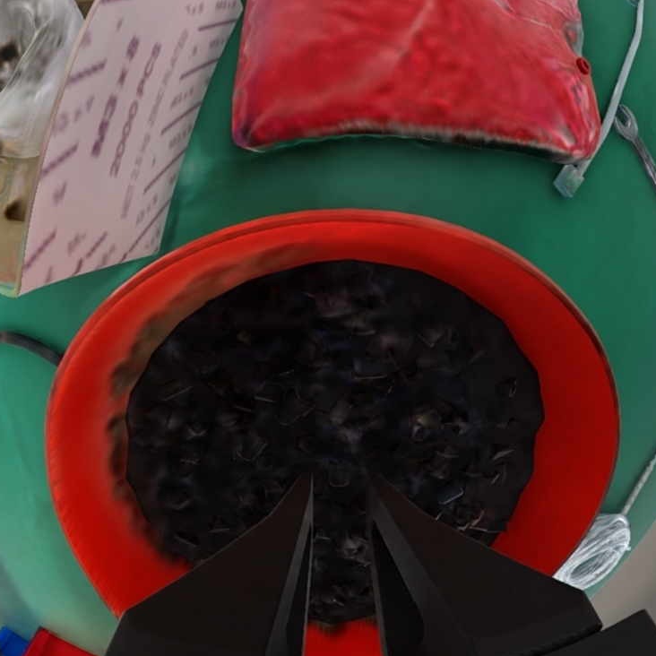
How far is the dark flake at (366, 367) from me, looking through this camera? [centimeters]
9.8
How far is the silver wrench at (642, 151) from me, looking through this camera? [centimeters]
12.3
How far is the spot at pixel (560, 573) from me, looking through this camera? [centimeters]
17.8
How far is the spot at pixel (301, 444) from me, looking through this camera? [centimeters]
10.8
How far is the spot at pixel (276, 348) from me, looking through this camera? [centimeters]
9.6
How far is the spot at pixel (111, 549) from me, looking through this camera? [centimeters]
8.6
